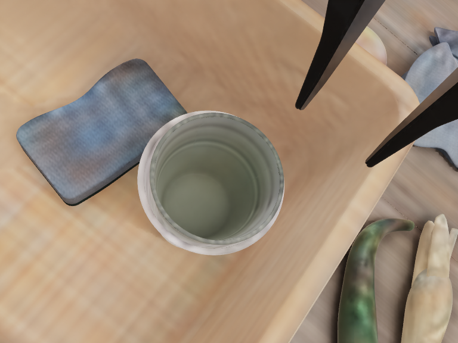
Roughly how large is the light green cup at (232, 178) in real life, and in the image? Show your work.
Real size ≈ 7.7 cm
Edge pixels: (149, 178), (283, 178)
Size in pixels = 283 - 149 = 134 px
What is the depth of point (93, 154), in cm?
33.9
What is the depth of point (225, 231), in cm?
31.9
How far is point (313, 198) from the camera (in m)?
0.32
